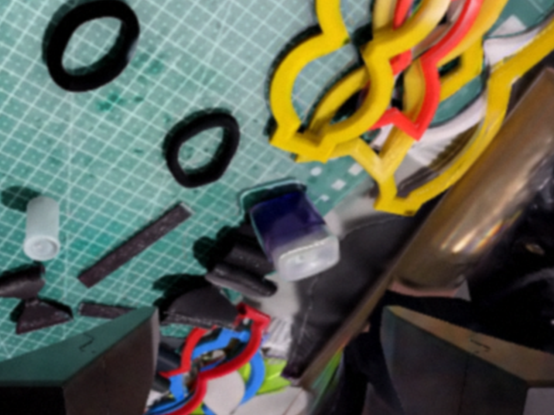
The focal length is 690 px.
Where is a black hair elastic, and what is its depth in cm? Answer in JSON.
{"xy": [75, 85], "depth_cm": 29.9}
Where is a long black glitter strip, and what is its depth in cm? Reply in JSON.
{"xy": [105, 270], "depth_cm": 39.2}
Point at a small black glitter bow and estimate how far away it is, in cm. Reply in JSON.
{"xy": [40, 318], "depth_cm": 40.2}
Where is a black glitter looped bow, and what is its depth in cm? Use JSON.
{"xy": [246, 261], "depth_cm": 39.6}
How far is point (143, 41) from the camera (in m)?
0.300
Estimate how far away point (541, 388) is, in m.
0.112
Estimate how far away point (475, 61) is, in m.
0.334
